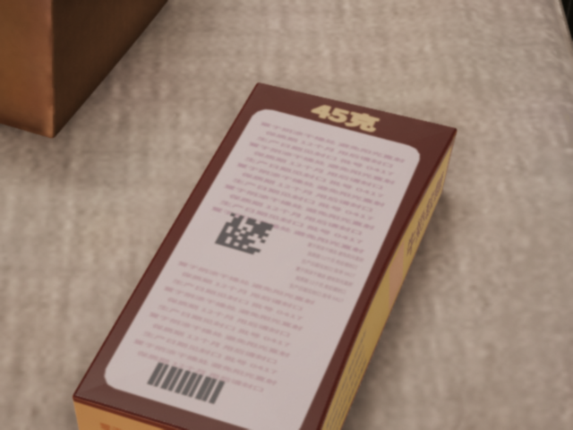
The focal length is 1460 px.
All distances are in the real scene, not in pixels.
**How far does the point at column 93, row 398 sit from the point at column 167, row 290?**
0.034 m

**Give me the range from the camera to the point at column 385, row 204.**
0.359 m

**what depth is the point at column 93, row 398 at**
0.315 m

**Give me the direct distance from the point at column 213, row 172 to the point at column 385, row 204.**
0.044 m

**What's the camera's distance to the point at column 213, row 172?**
0.364 m

